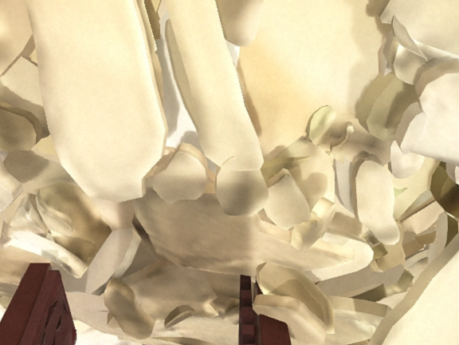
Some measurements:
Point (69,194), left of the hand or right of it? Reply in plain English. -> To grasp point (69,194), the jaws have to slide left.
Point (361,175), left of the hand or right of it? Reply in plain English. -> To grasp point (361,175), the jaws have to slide right.
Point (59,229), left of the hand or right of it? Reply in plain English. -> To grasp point (59,229), the jaws have to slide left.
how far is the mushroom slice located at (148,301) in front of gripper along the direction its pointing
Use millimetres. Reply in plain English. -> The axial distance from the jaws to the mushroom slice located at (148,301) is 5 mm.
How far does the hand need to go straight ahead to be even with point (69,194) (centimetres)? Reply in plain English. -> Along where the gripper points, the separation between its tips and point (69,194) is 1.5 cm.
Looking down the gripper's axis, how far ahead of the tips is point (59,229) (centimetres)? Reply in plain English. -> In the gripper's forward direction, the gap from the tips to point (59,229) measures 1.1 cm.
